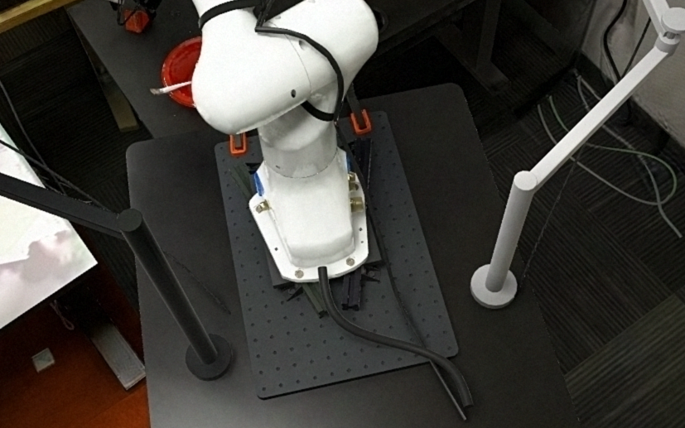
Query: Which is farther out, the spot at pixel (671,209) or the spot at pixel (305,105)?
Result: the spot at pixel (671,209)
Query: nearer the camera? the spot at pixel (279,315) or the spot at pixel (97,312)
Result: the spot at pixel (279,315)
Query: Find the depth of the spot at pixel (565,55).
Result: 2.61 m
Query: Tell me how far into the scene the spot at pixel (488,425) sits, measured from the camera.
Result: 1.19 m
